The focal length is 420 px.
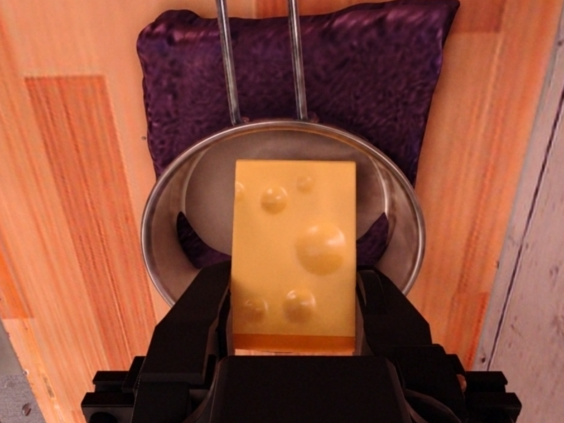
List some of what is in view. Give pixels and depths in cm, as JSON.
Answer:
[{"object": "yellow toy", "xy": [285, 206], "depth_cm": 12.9}]

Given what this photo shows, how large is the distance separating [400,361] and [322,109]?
0.298 ft

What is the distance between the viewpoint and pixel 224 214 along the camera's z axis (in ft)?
0.564

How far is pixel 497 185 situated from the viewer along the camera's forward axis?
0.601 ft

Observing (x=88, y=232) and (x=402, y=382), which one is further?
(x=88, y=232)

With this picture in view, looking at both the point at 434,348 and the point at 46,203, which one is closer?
the point at 434,348

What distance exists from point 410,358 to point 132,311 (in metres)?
0.158

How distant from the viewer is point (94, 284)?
20.4 centimetres

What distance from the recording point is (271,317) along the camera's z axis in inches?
4.90

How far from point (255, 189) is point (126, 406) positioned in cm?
6.8

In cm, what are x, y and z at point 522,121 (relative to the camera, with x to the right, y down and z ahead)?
(9.9, -3.7, 17.0)

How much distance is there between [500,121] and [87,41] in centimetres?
16.5

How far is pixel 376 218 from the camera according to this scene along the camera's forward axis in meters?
0.172

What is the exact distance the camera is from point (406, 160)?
0.160 metres

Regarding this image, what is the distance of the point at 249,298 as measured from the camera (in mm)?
125

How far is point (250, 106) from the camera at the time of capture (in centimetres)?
15.0

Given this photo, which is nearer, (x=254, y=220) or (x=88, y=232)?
(x=254, y=220)

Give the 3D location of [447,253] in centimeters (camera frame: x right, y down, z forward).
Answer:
(7.9, 2.0, 19.9)
